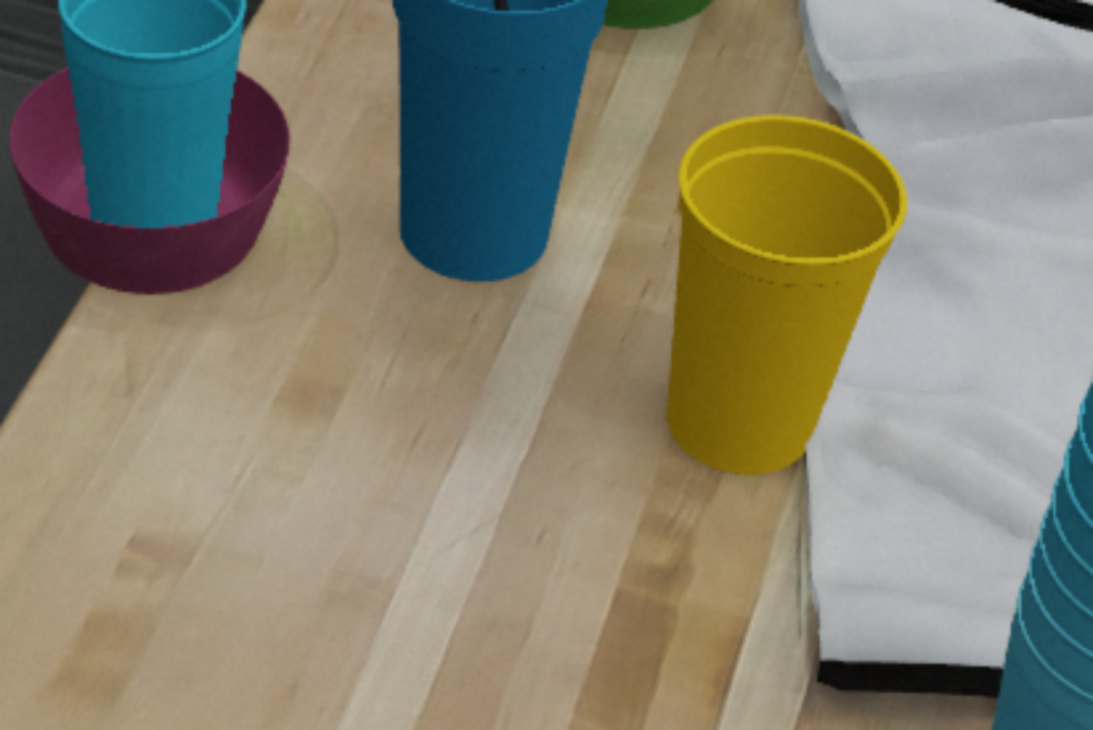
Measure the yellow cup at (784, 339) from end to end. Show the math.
Physical size ≈ 14.1 cm
Edges: (777, 469), (797, 116)
Size in pixels = sqrt((797 - 777)^2 + (469 - 116)^2) = 354 px
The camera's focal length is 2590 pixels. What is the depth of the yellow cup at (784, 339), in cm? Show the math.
Depth = focal length * physical size / size in pixels = 2590 * 14.1 / 354 = 103.2 cm
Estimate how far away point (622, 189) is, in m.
1.169
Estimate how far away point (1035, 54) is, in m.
1.250
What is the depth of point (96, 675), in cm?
95.7
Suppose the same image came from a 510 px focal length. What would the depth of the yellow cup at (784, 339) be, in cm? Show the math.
Depth = focal length * physical size / size in pixels = 510 * 14.1 / 354 = 20.3 cm
